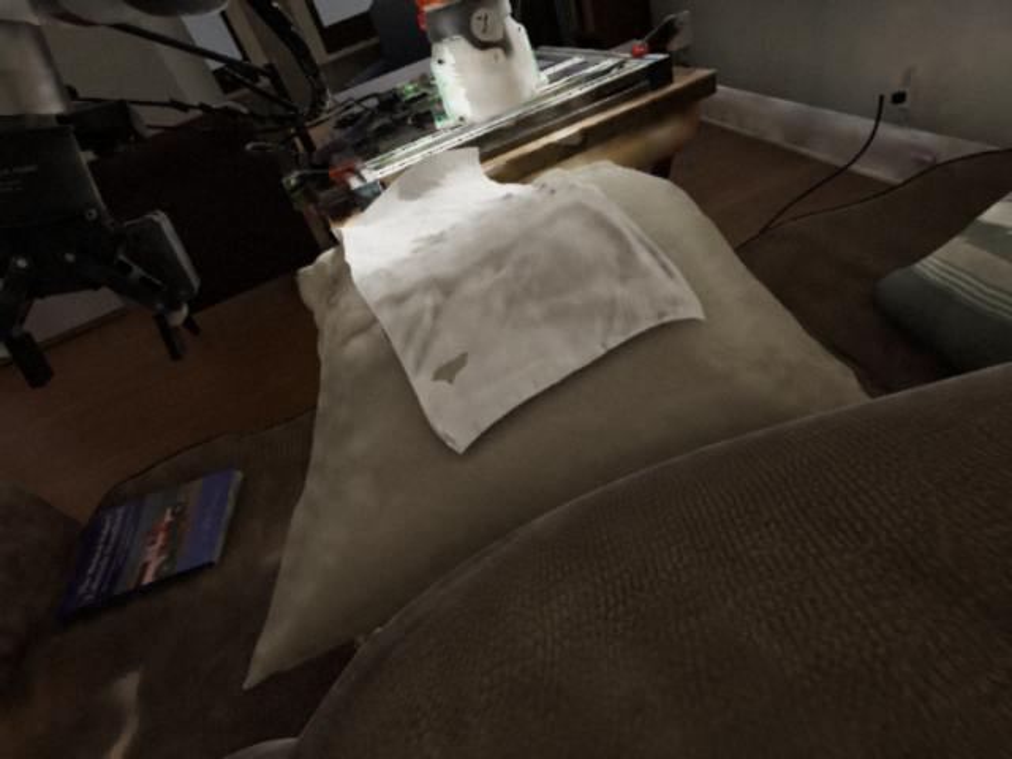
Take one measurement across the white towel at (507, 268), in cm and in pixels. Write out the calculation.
Physical size ≈ 19.2 cm
Edge pixels: (387, 335), (619, 207)
Size in the image = √((619 − 387)² + (335 − 207)²) = 265 px
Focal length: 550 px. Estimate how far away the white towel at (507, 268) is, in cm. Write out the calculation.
Distance = focal length × physical size ÷ size in the image = 550 × 19.2 ÷ 265 = 39.8 cm
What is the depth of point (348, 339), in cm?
43.5
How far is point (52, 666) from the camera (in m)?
0.647
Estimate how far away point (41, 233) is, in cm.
35.2
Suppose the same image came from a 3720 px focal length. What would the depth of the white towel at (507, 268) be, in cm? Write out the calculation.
Distance = focal length × physical size ÷ size in the image = 3720 × 19.2 ÷ 265 = 269.5 cm
